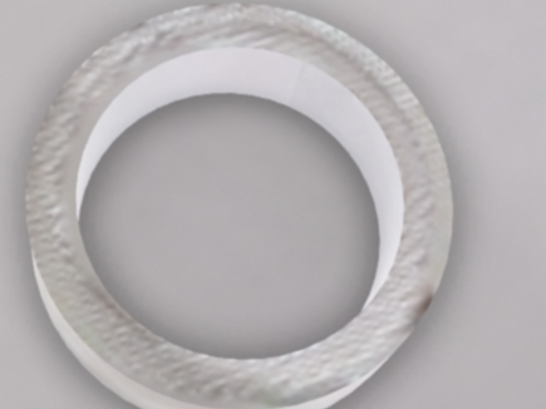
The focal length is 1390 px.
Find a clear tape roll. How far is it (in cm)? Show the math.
Location: (260, 47)
Edge pixels: (81, 364), (384, 61)
Size in the image = √((384 − 81)² + (364 − 61)²) = 429 px
True size ≈ 5.1 cm
Depth = focal length × true size / size in the image = 1390 × 5.1 / 429 = 16.5 cm
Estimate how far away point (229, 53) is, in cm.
16.7
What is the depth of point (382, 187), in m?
0.171
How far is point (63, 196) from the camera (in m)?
0.159
